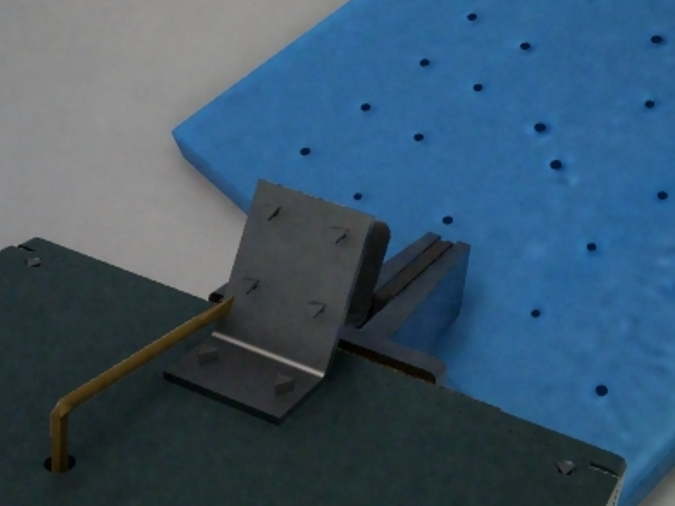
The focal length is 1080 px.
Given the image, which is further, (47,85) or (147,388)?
(47,85)

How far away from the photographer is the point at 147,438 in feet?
0.666

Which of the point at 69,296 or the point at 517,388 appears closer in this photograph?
the point at 69,296

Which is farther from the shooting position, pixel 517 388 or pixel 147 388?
pixel 517 388

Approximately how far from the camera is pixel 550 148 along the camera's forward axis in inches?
13.60

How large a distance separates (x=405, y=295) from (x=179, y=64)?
7.08 inches

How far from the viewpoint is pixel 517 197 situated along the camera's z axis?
337mm

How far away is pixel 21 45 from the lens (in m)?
0.439

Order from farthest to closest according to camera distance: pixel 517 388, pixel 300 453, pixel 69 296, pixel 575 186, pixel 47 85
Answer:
pixel 47 85
pixel 575 186
pixel 517 388
pixel 69 296
pixel 300 453

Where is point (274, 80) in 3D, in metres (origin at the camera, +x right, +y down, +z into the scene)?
(-0.022, -0.061, 0.384)

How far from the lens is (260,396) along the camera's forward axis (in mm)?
214

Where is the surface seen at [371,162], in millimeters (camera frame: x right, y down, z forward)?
(11, -30, 356)

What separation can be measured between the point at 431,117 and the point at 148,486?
20.1 cm

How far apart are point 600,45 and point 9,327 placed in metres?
0.225

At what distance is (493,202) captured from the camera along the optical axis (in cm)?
33.8

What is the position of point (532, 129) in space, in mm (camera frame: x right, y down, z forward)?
(64, -41, 351)

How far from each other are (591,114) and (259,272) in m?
0.166

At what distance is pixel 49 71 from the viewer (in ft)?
1.405

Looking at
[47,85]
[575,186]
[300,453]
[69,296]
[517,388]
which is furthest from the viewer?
[47,85]

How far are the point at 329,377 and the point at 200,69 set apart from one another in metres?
0.218

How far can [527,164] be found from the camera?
34.4 centimetres

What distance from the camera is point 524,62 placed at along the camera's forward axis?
1.206 feet

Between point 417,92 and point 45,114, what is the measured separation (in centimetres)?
14.4
